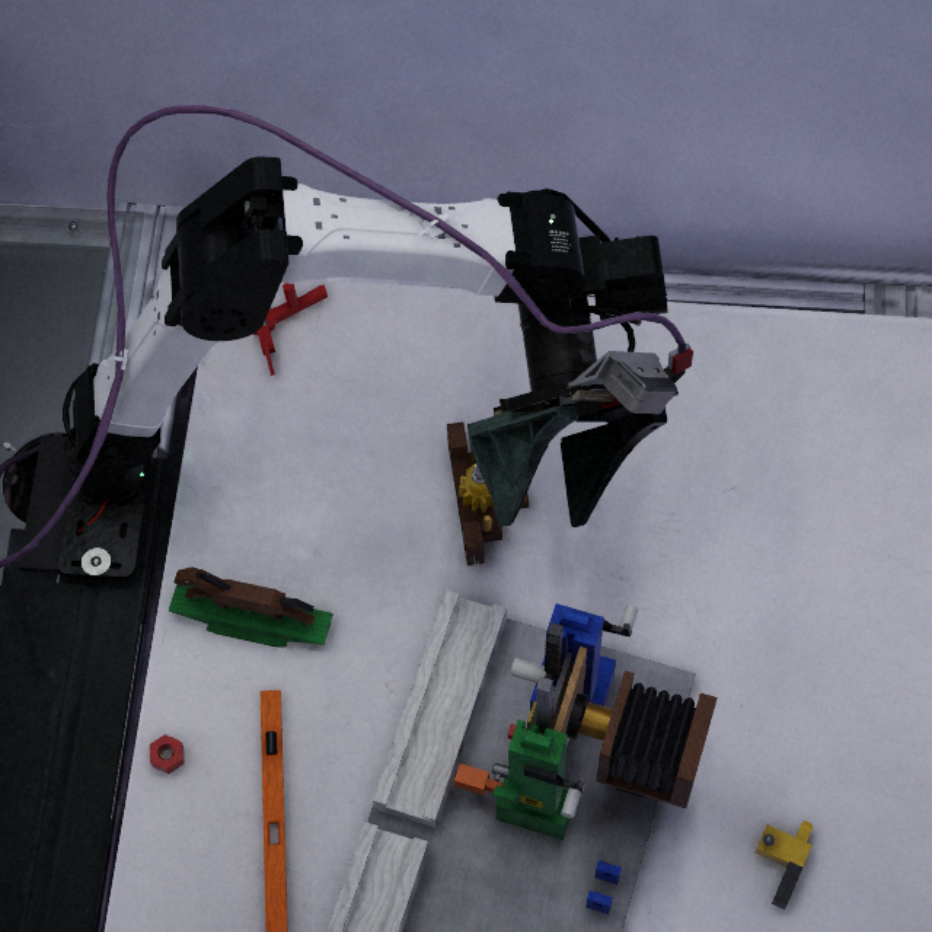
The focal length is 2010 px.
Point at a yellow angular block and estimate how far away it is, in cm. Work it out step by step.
Location: (781, 843)
Edge pixels: (756, 849), (802, 868)
Size in the image = √((802 − 756)² + (868 − 849)²) = 50 px
Real size ≈ 4.1 cm
Depth = focal length × real size / size in the image = 2010 × 4.1 / 50 = 164.8 cm
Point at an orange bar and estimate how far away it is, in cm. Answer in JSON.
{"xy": [273, 717], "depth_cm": 176.2}
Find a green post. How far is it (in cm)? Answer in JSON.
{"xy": [527, 750], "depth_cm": 154.4}
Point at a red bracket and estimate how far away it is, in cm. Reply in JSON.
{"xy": [265, 337], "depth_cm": 191.7}
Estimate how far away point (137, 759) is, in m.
1.755
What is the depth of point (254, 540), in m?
1.842
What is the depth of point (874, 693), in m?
1.766
